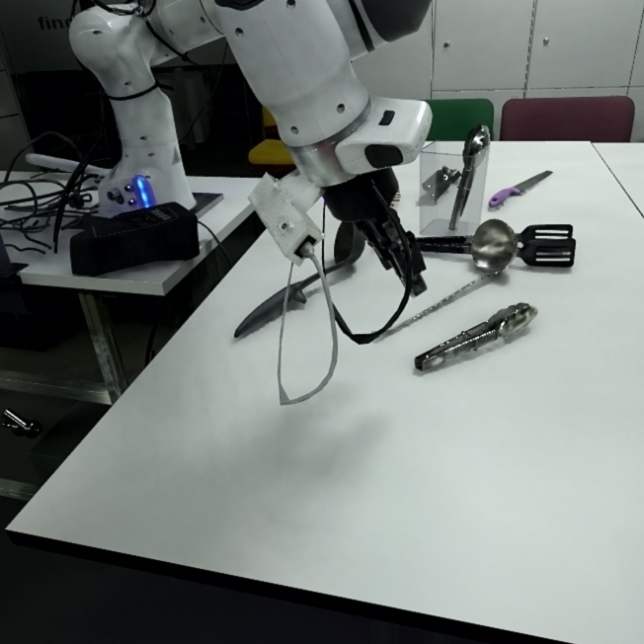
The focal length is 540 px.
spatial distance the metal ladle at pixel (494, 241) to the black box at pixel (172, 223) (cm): 55.6
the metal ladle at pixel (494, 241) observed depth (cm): 91.7
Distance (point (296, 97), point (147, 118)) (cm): 70.9
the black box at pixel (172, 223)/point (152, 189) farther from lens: point (152, 189)
